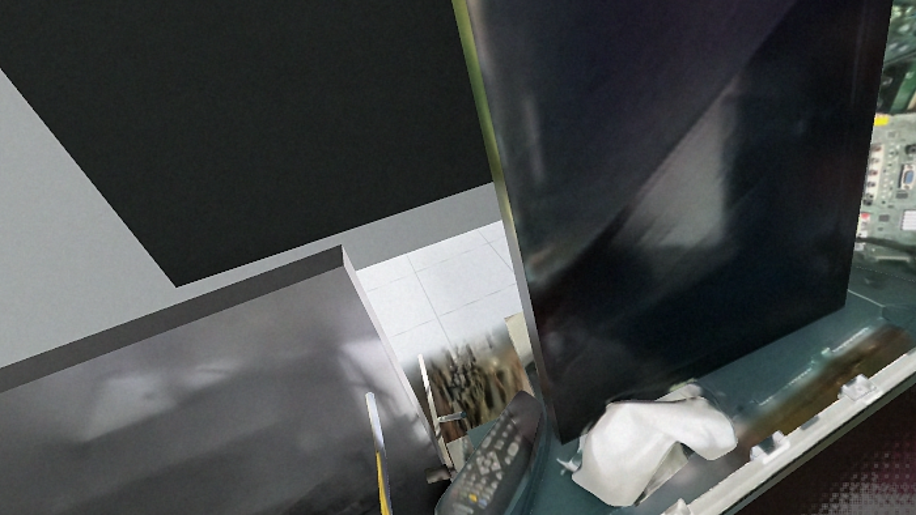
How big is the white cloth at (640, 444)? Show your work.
Actual size: about 15.4 cm
Opposite edges: (575, 483), (712, 402)
Size in the image = sqrt((712 - 575)^2 + (483 - 402)^2) = 159 px
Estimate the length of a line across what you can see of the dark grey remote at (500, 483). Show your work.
Actual size: about 6.3 cm
Opposite edges: (467, 461), (519, 496)
Size in the image = sqrt((519 - 467)^2 + (496 - 461)^2) = 63 px
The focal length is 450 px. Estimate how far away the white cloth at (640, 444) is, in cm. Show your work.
Depth = focal length * actual size / size in the image = 450 * 15.4 / 159 = 43.6 cm
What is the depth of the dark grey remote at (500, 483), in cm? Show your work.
Depth = focal length * actual size / size in the image = 450 * 6.3 / 63 = 45.0 cm
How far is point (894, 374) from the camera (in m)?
0.399
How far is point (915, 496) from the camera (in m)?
0.327
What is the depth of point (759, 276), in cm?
49.2
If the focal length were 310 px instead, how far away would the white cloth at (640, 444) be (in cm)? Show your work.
Depth = focal length * actual size / size in the image = 310 * 15.4 / 159 = 30.0 cm
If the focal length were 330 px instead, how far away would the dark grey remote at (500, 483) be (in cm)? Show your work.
Depth = focal length * actual size / size in the image = 330 * 6.3 / 63 = 33.0 cm
